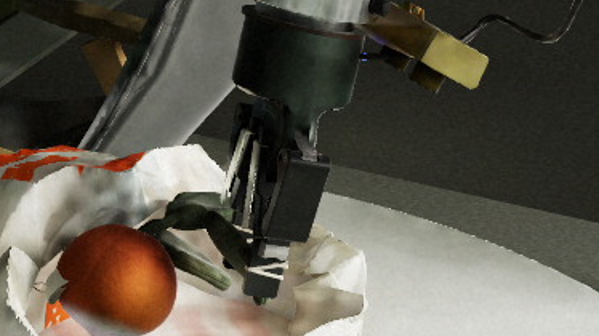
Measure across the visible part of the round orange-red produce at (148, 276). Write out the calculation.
Physical size ≈ 6.6 cm
Endpoints: (122, 224), (167, 315)
Size in the image = √((167 - 122)² + (315 - 224)²) = 102 px
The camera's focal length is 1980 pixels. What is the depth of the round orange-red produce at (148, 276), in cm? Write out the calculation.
Distance = focal length × physical size / size in the image = 1980 × 6.6 / 102 = 128.1 cm
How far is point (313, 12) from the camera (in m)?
1.176
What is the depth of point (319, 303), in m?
1.358
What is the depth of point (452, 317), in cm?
142.7
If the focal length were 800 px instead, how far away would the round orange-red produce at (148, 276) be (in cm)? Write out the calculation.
Distance = focal length × physical size / size in the image = 800 × 6.6 / 102 = 51.8 cm
